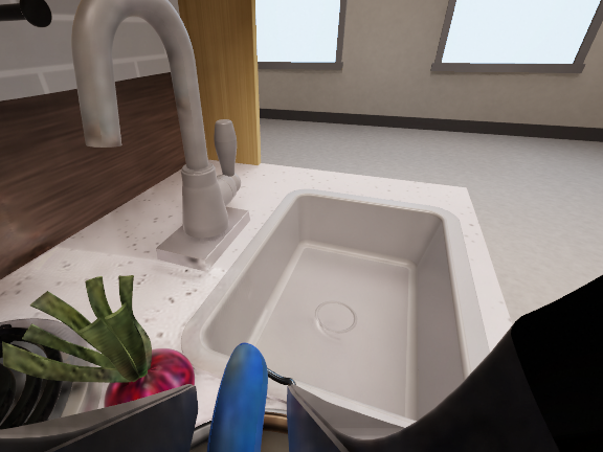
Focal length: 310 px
Looking at this frame, should the TCP go left to align with the faucet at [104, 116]?
[a] Yes
[b] No
[a]
How far ahead of the fingertips, along the approach axis, is the purple onion?
0.7 inches.
Gripper needs to go left or right to reach the tap lever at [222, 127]?
[a] right
[b] left
[b]
Which horizontal and vertical shift centers the end effector on the purple onion?
[a] right by 1.9 inches, then up by 0.4 inches
[b] left by 1.9 inches, then up by 0.4 inches
[b]
In the tool frame, what's the up-or-down component of the offset to the faucet from the tool axis?
[a] down by 3.4 inches
[b] up by 3.4 inches
[b]
tcp to the blue handled utensil along the approach axis, how far
0.3 inches.
From the fingertips, how far forward (along the gripper axis) is the tap lever?
[a] 4.4 inches
[b] 8.9 inches
[b]
